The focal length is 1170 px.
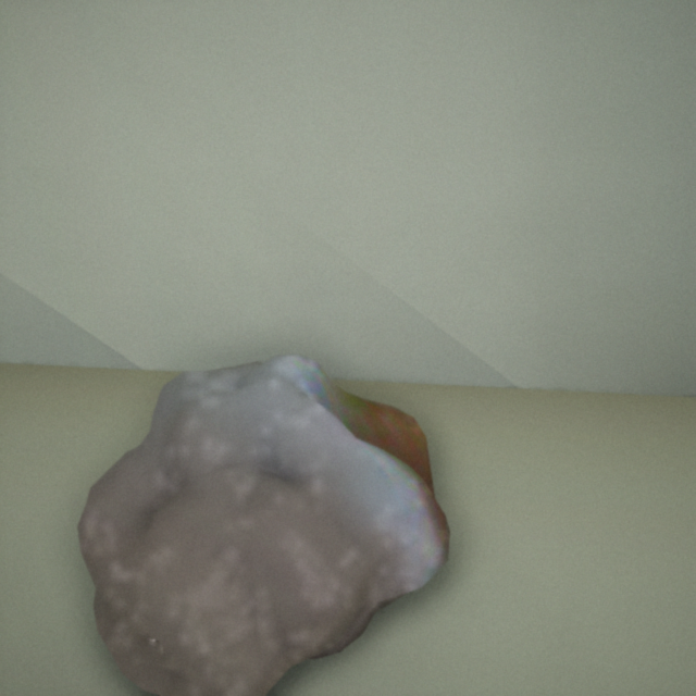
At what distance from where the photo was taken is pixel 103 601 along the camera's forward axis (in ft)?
0.800

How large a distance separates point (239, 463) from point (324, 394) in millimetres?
33

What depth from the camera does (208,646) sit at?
22.1 cm

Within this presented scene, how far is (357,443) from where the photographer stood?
251 millimetres

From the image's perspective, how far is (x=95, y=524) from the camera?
0.807 feet

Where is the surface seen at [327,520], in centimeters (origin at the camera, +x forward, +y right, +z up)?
(23.3, -0.4, -3.4)

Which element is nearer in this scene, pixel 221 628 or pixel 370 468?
pixel 221 628

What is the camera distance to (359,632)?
9.47 inches

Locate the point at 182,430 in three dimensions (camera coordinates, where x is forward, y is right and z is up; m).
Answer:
(0.252, -0.036, -0.018)

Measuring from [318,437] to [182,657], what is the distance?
5.4cm

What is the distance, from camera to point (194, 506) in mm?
238

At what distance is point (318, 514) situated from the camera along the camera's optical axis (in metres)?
0.232

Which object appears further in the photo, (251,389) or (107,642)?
(251,389)

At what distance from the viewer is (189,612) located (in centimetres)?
22.2

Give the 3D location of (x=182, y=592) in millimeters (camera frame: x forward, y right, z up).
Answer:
(224, -32, -47)

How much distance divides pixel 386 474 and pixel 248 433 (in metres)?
0.032

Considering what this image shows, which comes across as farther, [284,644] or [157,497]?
[157,497]

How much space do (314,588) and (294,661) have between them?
0.018 m

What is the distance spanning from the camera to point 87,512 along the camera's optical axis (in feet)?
0.815

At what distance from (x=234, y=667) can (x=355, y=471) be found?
47 millimetres
